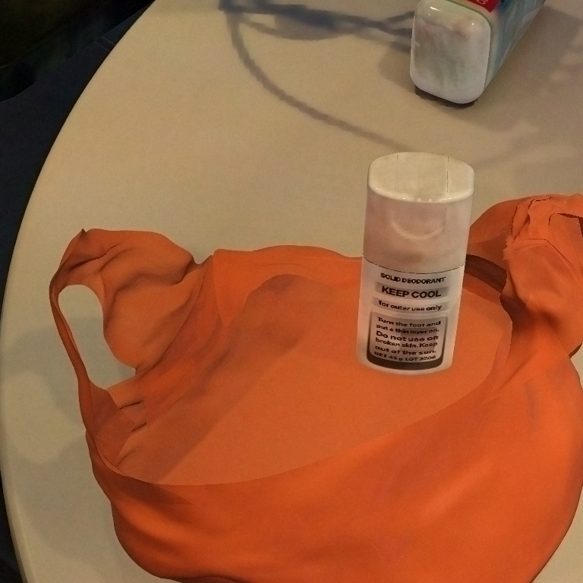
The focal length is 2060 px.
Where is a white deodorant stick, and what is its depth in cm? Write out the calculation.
Position in the image: (401, 301)
Edges: (358, 311), (457, 321)
Size in pixels = √((457 − 358)² + (321 − 311)²) = 100 px
Physical size ≈ 4.5 cm
Depth = focal length × physical size / size in pixels = 2060 × 4.5 / 100 = 92.7 cm
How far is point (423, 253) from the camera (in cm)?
88.0
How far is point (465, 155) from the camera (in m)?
1.043
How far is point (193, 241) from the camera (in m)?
1.007
